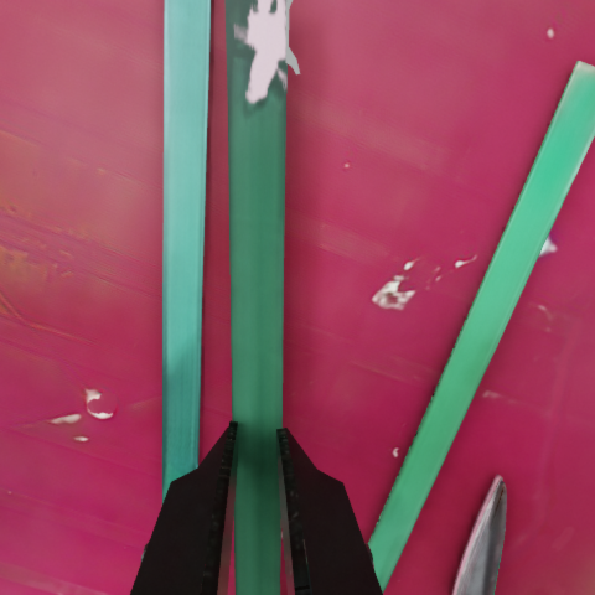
Operator: can u tell if the teal green strip at 193,98 is left or right of gripper
Robot: Left.
Operator: I want to point straight at the teal green strip at 193,98. In my camera view, up or down?
Robot: Up.
Operator: After a 0.3 inches push forward along its pointing axis, is the end effector still shy of the orange handled scissors at 485,567?
Robot: Yes.
Operator: Quick check: fingertips to the teal green strip at 193,98, along the approach axis, how far in inches?
Robot: ~1.0 inches.
Operator: Please state the horizontal and vertical adjustment that aligns the gripper's axis with the orange handled scissors at 485,567. In inches, please.
Robot: 4.1 inches right / 3.2 inches down.
